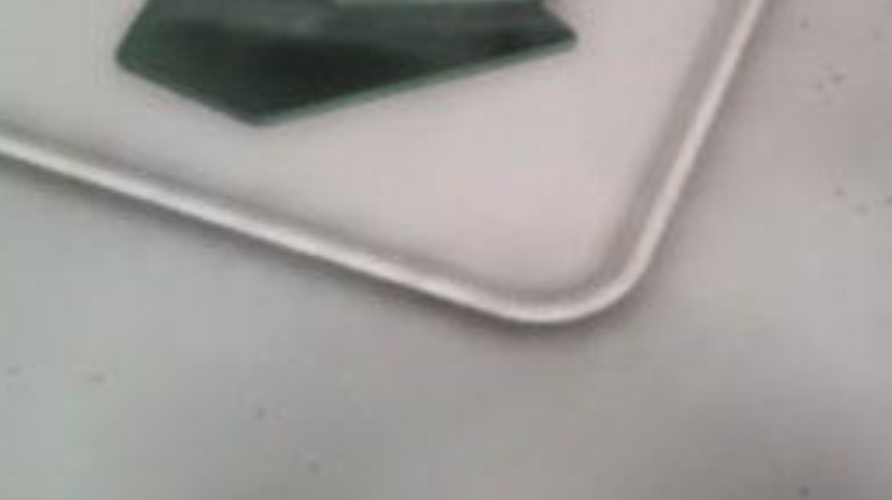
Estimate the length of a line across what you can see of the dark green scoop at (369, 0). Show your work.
Real size ≈ 11.8 cm
Edges: (146, 0), (535, 0)
Size in pixels = 535 − 146 = 389 px
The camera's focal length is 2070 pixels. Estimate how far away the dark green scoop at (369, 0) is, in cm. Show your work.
Distance from the camera = focal length × real size ÷ size in pixels = 2070 × 11.8 ÷ 389 = 62.8 cm
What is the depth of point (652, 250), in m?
0.587
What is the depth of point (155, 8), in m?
0.630
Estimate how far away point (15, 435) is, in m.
0.537
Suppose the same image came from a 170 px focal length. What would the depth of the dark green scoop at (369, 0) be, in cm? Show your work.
Distance from the camera = focal length × real size ÷ size in pixels = 170 × 11.8 ÷ 389 = 5.2 cm
